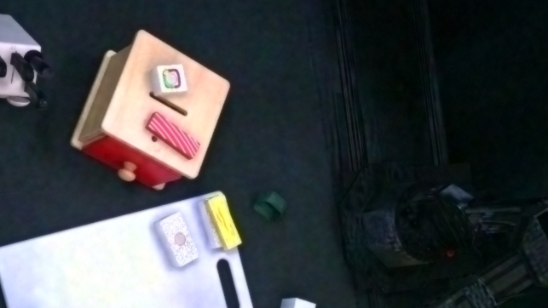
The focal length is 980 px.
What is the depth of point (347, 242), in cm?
149.1
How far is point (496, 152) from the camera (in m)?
1.602
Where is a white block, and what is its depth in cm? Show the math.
Pixel: (187, 251)
Edge pixels: (165, 216), (187, 263)
Size in the image = √((187 - 165)² + (263 - 216)²) = 52 px
Physical size ≈ 7.2 cm
Distance = focal length · physical size / size in the image = 980 · 7.2 / 52 = 135.7 cm
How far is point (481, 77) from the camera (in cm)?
157.7
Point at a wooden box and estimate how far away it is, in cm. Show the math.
Pixel: (152, 164)
Edge pixels: (124, 180), (177, 50)
Size in the image = √((177 - 124)² + (180 - 50)²) = 140 px
Physical size ≈ 18.5 cm
Distance = focal length · physical size / size in the image = 980 · 18.5 / 140 = 129.5 cm
